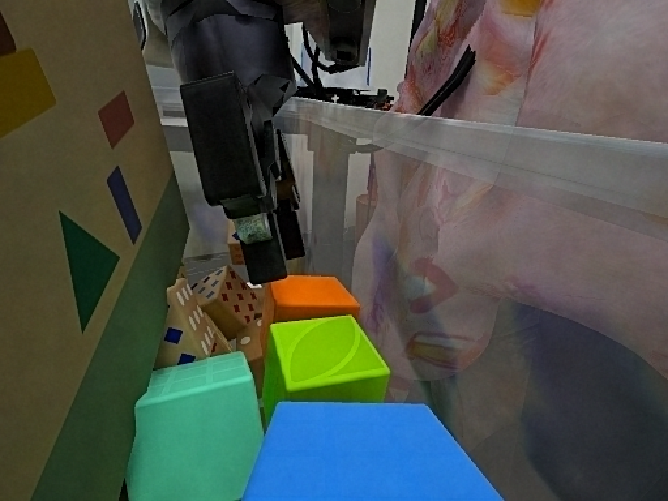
Prompt: Estimate the distance between the camera and the spot at <214, 26>.
Response: 7 in.

Prompt: what is distance of the spot at <84, 499> to the camera
Response: 4 in.

Prompt: Give me the range from the camera to the spot at <116, 337>.
Response: 5 in.

Prompt: Tell me the distance between the spot at <116, 337> and the spot at <214, 26>.
Response: 6 in.

